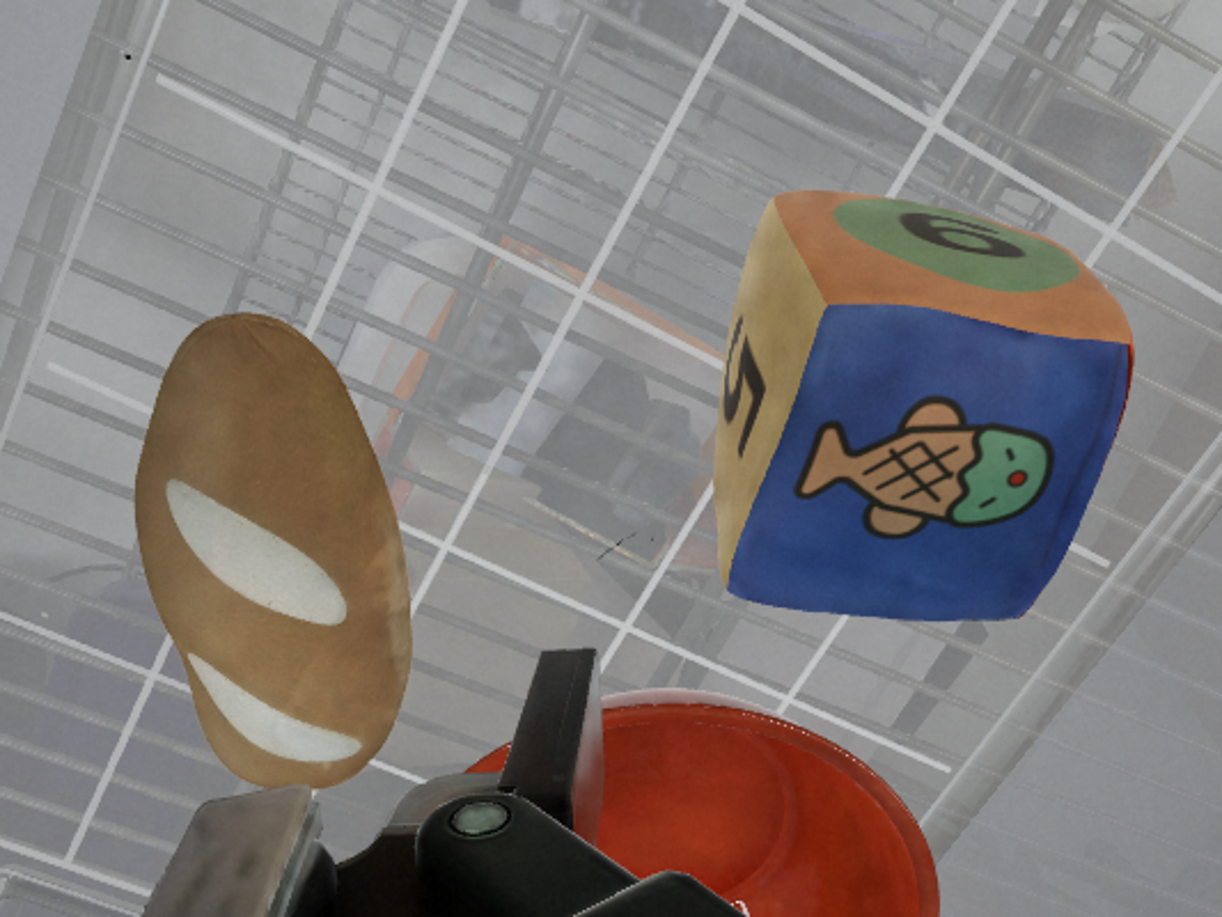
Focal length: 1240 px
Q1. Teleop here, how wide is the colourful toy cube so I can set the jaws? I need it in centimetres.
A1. Somewhere near 9.3 cm.

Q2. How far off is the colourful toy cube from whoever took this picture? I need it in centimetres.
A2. I'd say 26.6 cm.

